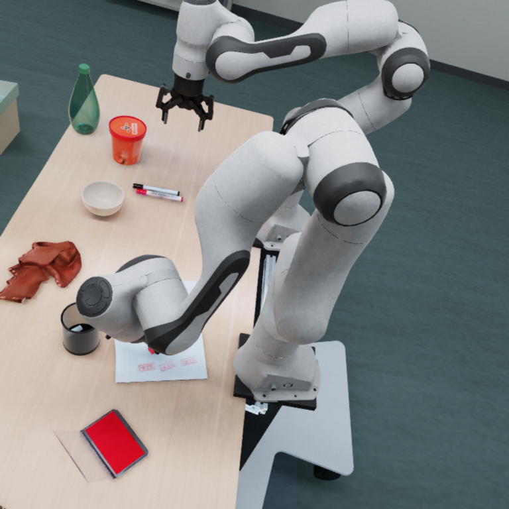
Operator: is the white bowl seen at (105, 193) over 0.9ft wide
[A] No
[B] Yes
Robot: A
